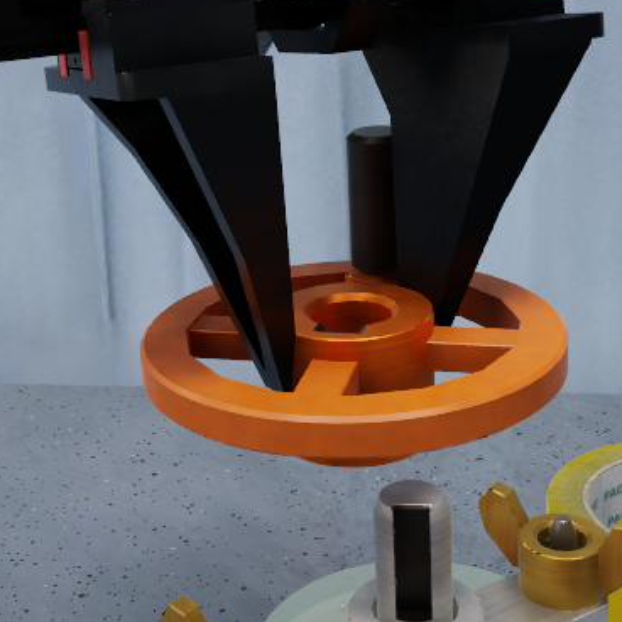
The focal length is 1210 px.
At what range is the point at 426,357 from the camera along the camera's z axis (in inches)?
10.60

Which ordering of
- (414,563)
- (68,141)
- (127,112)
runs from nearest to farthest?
(127,112), (414,563), (68,141)

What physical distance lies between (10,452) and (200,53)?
44.9 centimetres

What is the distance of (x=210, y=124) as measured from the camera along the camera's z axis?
0.726ft

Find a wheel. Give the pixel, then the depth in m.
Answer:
[386,413], 0.233 m

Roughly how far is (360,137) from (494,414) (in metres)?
0.09

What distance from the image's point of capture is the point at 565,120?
638mm

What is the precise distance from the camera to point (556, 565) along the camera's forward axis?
0.31 metres

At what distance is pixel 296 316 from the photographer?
0.27m

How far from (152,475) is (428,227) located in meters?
0.35

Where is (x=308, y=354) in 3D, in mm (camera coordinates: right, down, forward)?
(-1, 9, 262)

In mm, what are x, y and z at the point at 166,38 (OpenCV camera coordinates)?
(-27, -50, 218)

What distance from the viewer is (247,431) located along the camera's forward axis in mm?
238

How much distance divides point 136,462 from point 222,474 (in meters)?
0.05

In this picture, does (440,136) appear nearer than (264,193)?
No

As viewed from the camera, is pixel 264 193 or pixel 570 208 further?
pixel 570 208

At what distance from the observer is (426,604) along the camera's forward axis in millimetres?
291

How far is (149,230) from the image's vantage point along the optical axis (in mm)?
699
